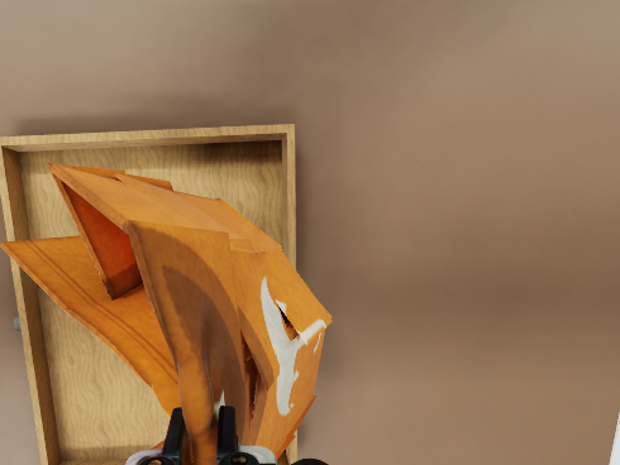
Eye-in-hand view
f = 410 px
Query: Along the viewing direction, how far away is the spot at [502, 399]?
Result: I'd estimate 535 mm.
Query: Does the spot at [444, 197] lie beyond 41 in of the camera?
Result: no
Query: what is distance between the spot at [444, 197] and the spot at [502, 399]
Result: They're about 262 mm apart.
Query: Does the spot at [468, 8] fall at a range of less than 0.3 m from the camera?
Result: no
